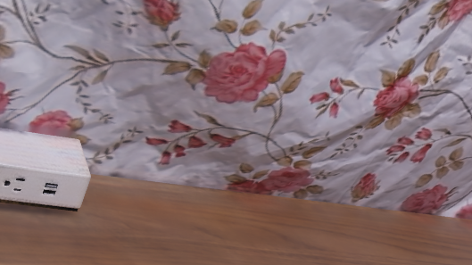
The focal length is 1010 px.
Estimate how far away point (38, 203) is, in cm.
104.7
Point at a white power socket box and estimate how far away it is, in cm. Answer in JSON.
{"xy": [45, 162], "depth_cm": 103.7}
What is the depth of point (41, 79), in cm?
104.9
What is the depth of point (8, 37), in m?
1.008
